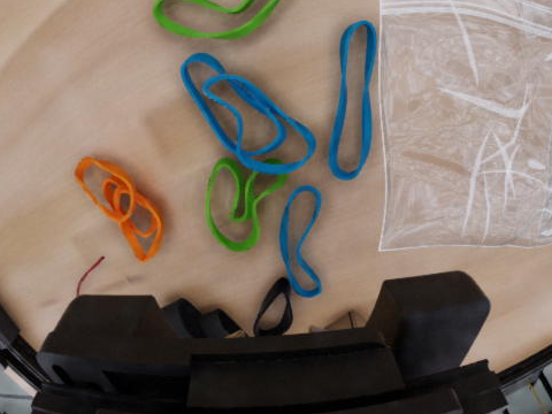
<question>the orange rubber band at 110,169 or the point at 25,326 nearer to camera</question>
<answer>I'd say the orange rubber band at 110,169.</answer>
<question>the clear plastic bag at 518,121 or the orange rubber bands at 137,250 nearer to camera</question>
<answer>I'd say the clear plastic bag.</answer>
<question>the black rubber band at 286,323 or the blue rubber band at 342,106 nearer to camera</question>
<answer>I'd say the blue rubber band.</answer>
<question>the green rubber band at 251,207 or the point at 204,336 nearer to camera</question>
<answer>I'd say the green rubber band at 251,207.</answer>
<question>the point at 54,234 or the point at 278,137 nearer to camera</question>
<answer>I'd say the point at 278,137.</answer>
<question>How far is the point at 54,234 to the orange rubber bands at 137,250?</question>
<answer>roughly 8.2 centimetres</answer>
